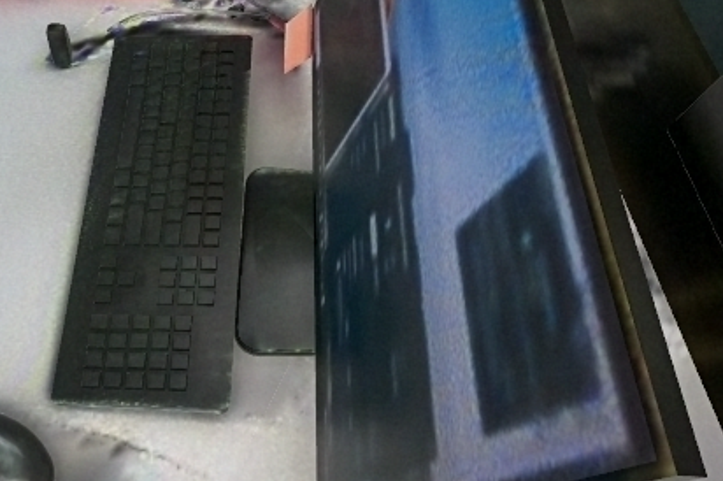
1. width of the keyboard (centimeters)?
roughly 15.6 centimetres
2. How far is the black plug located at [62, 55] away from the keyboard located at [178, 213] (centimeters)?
Somewhere around 23.8 centimetres.
